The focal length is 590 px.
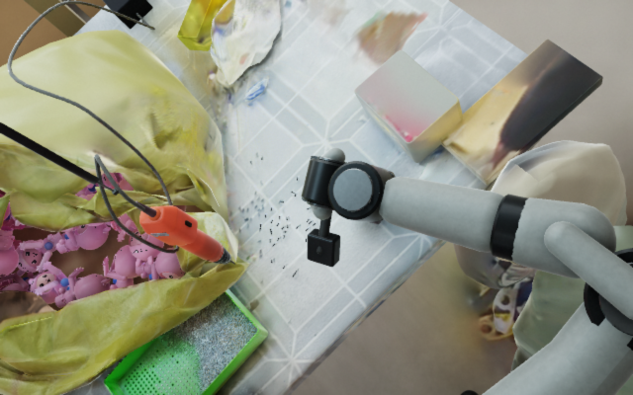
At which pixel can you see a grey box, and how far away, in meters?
[416, 97], 0.893 meters

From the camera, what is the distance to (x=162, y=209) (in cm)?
69.4

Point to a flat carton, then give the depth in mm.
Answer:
[537,100], 881 mm

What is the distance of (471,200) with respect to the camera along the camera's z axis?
0.575 metres

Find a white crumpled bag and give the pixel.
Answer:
[233, 36]

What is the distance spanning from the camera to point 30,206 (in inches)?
34.78

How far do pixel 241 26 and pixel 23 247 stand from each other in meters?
0.570

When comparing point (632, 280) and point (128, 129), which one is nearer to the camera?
point (632, 280)

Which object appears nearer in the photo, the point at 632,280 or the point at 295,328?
the point at 632,280

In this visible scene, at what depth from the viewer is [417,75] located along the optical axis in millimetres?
905

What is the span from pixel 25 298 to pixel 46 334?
8.2 cm

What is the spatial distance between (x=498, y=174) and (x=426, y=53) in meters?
0.259

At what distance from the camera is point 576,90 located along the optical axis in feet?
2.840

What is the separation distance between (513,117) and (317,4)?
453 mm

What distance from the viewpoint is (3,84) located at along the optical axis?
38.80 inches

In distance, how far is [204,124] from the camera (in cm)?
101.9

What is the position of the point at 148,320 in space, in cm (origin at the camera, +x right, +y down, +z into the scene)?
(-26.6, 19.6, 93.2)

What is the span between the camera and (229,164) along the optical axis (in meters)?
1.060

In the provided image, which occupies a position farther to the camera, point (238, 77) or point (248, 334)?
point (238, 77)

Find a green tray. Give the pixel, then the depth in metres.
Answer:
(158, 378), 0.946 metres

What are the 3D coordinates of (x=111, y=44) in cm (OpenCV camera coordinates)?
(-38.0, -28.3, 108.7)

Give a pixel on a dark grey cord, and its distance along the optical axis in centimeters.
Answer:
[115, 132], 72.6 centimeters
